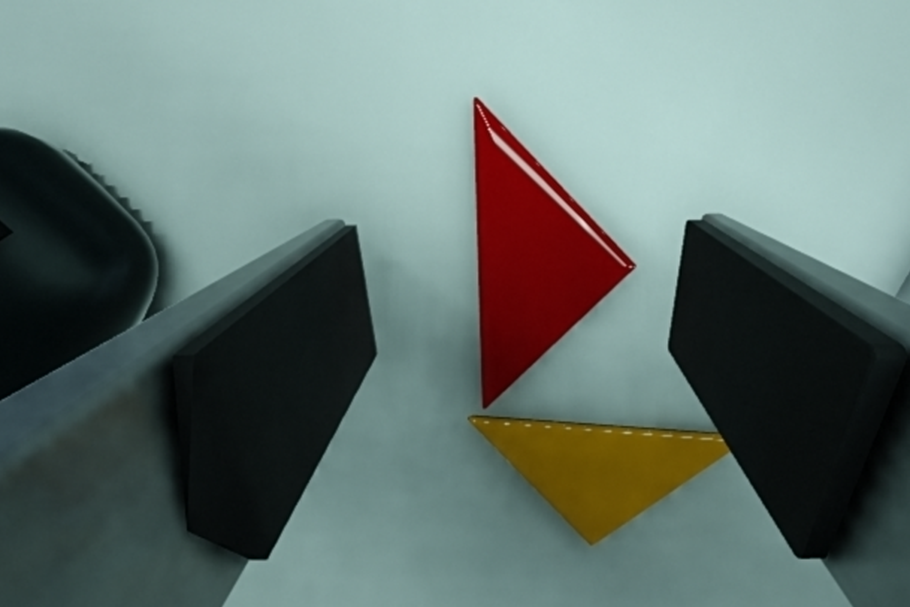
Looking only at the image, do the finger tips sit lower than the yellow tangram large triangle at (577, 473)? no
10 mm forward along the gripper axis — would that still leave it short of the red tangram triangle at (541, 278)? yes
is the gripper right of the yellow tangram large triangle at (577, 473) no
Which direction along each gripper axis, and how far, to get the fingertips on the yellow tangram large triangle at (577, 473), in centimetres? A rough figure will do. 2 cm to the right, 7 cm down and 2 cm forward
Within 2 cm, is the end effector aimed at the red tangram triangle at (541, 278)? yes
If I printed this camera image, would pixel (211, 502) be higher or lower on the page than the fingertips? lower
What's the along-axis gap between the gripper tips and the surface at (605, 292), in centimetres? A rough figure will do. 3 cm
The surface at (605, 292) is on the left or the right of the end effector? right
